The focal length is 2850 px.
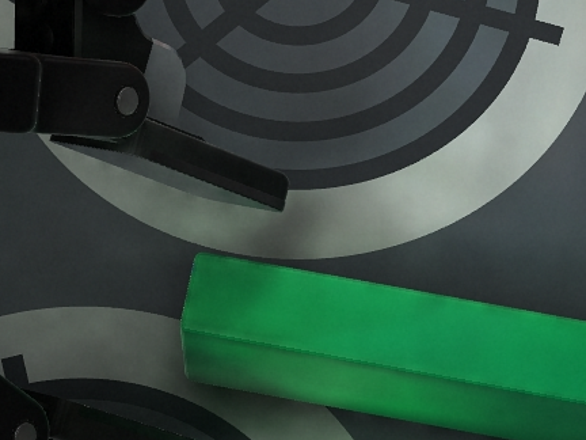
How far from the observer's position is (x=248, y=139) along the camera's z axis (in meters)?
0.52

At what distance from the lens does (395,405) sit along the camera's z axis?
0.49 metres

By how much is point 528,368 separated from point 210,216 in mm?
73

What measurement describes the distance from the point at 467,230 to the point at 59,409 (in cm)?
10.0

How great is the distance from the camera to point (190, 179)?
0.47m

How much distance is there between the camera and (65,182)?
0.52 metres

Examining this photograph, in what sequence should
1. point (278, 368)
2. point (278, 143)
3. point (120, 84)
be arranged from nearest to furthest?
point (120, 84) < point (278, 368) < point (278, 143)

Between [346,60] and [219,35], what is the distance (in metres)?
0.02

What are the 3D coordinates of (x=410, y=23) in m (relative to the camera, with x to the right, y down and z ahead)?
(0.022, -0.037, 0.531)

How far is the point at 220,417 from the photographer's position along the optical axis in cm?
50.3

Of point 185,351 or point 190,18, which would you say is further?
point 190,18

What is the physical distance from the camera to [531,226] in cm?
51.6

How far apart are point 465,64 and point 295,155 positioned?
37 mm

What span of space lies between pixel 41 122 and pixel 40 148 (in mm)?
87

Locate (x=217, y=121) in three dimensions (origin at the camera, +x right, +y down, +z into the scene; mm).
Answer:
(-14, -18, 523)

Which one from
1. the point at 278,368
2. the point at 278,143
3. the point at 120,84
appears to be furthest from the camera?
the point at 278,143

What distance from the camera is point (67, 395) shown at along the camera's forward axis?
504mm

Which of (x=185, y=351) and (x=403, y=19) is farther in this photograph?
(x=403, y=19)

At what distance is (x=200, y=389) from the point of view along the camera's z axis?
1.656 feet

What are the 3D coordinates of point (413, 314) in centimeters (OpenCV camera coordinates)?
(2.0, 1.6, 47.9)

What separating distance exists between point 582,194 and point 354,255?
0.04 meters

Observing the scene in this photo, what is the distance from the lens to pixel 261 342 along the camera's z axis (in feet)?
1.57

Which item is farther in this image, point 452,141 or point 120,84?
point 452,141
